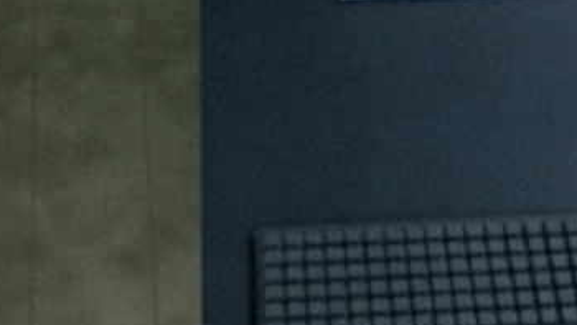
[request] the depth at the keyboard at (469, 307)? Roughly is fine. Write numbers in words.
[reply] One hundred twenty-one centimetres
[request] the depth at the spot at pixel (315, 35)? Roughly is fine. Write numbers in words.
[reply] One hundred forty-four centimetres
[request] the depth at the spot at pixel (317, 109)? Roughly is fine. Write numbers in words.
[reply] One hundred thirty-eight centimetres
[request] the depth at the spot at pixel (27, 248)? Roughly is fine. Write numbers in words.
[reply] Two hundred sixteen centimetres
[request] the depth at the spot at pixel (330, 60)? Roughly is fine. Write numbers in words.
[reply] One hundred forty-two centimetres
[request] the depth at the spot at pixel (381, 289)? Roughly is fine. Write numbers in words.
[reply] One hundred twenty-three centimetres
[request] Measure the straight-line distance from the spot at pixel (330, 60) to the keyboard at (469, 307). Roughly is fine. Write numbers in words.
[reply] Thirty-four centimetres
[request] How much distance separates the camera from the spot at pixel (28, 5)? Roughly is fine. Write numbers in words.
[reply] Two hundred forty-eight centimetres
